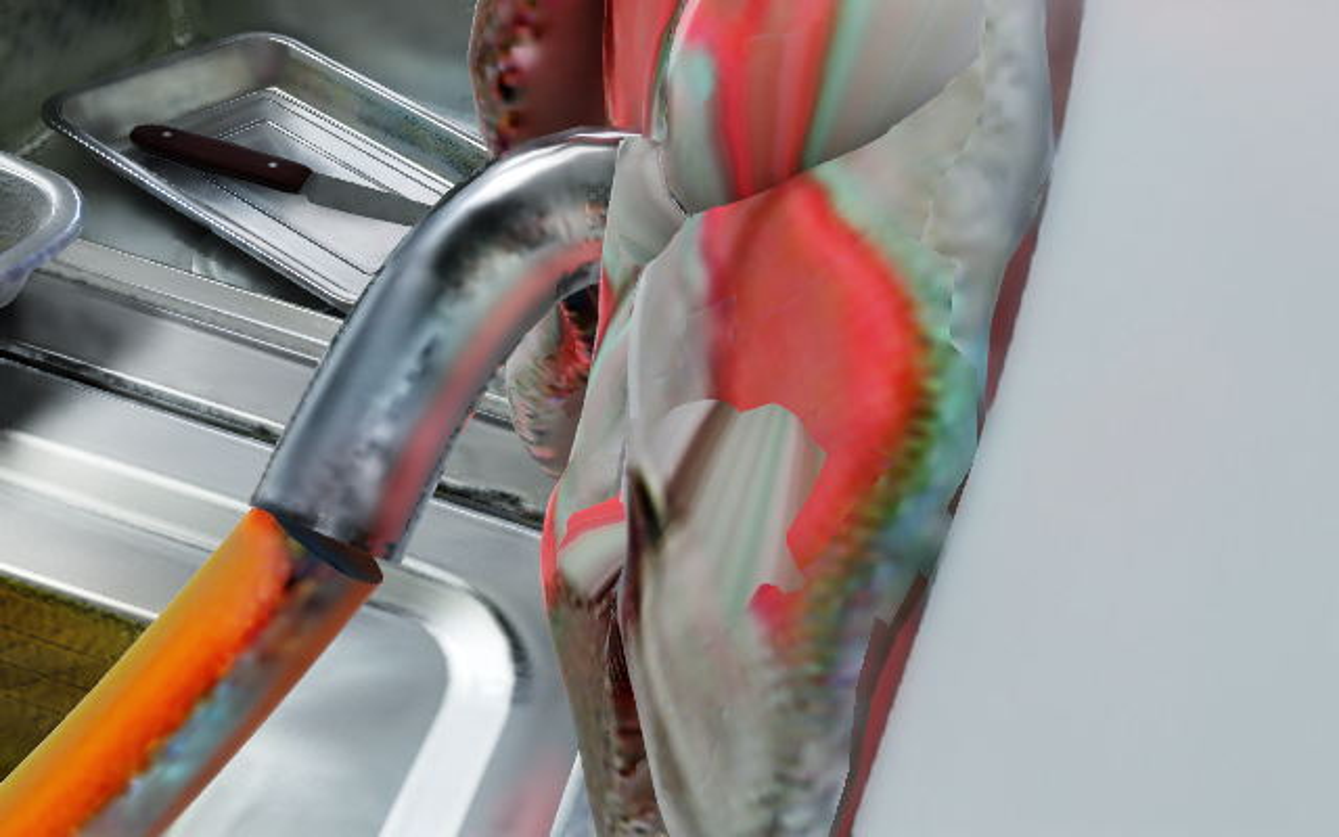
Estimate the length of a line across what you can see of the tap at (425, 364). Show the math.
True span ≈ 6.2 cm
Edge pixels: (309, 531), (593, 125)
Apparent span = √((593 - 309)² + (531 - 125)²) = 495 px
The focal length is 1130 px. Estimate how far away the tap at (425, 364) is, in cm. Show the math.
Depth = focal length × true span / apparent span = 1130 × 6.2 / 495 = 14.2 cm
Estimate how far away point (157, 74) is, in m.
0.779
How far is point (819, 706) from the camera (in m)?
0.104
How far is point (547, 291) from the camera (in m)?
0.149
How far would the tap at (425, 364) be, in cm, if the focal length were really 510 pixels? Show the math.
Depth = focal length × true span / apparent span = 510 × 6.2 / 495 = 6.4 cm
